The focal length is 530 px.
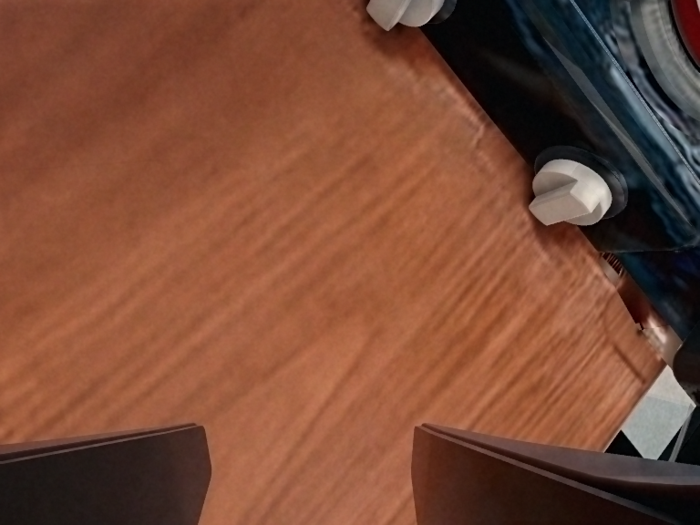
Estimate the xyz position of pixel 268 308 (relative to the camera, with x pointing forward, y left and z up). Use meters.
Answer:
(0.169, 0.026, -0.015)

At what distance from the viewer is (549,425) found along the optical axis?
0.679 ft

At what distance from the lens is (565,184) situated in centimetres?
18.3

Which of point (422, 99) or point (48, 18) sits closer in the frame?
point (48, 18)

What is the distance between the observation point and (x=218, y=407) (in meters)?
0.163

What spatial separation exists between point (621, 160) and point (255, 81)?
12.1 cm

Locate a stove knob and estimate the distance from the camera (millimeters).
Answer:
[557, 197], 182 millimeters

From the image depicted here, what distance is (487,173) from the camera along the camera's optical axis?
0.649ft

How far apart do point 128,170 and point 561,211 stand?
14.4 cm

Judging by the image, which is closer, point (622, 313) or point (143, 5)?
point (143, 5)

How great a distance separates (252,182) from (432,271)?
0.231 ft

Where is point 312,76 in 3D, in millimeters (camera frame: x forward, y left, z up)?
(174, 13, 62)

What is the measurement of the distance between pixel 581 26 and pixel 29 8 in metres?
0.159

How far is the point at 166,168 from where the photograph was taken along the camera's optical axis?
6.23 inches

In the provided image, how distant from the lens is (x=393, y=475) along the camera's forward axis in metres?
0.184

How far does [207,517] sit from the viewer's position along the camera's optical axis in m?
0.162

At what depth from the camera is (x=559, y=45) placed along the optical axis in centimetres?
15.8
